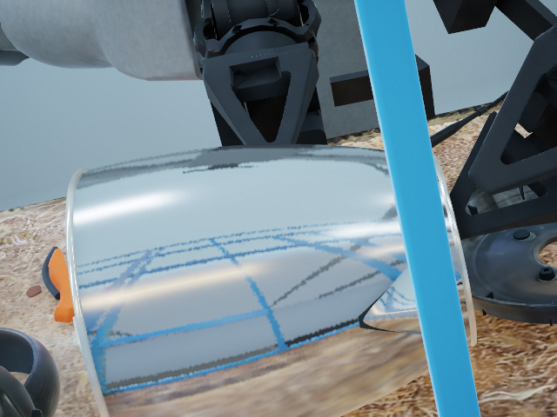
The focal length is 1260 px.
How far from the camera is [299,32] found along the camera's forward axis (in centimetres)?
84.0

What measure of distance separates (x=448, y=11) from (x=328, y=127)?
777 mm

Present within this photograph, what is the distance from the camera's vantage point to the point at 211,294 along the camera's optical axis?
586mm

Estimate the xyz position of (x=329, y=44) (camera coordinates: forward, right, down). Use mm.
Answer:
(1395, 56, -182)

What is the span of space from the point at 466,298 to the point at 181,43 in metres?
0.385

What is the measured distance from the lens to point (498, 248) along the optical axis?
783 millimetres

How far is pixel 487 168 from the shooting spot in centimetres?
57.6

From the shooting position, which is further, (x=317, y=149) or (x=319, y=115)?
(x=319, y=115)

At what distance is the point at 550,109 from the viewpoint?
0.643m

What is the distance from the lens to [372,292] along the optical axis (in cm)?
59.6

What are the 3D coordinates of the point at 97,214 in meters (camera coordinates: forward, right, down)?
(0.609, -0.087, 0.003)

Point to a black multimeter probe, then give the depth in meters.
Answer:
(441, 134), 0.932 meters

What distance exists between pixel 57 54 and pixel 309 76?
393 millimetres

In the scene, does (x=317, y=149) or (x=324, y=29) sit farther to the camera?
(x=324, y=29)

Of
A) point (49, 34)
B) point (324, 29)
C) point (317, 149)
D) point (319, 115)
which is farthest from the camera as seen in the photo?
point (324, 29)

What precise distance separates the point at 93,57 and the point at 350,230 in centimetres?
49.3

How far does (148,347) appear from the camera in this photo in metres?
0.587

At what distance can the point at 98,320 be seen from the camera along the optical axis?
588mm
